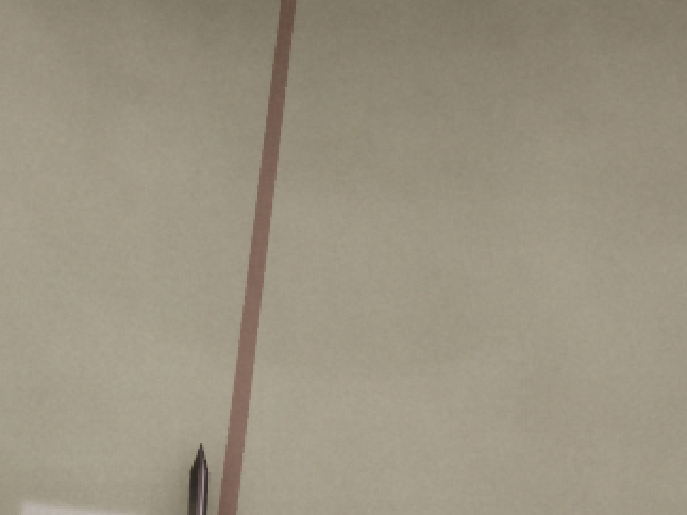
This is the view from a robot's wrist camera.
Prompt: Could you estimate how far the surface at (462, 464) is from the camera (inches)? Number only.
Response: 8.5

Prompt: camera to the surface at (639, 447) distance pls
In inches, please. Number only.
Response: 8.7

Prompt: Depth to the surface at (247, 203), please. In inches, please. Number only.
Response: 9.3

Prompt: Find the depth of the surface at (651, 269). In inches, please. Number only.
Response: 9.3

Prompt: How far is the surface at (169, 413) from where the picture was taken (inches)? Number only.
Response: 8.5

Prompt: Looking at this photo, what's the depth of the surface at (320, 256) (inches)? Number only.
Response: 9.1

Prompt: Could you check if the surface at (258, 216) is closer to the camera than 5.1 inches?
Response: Nope.

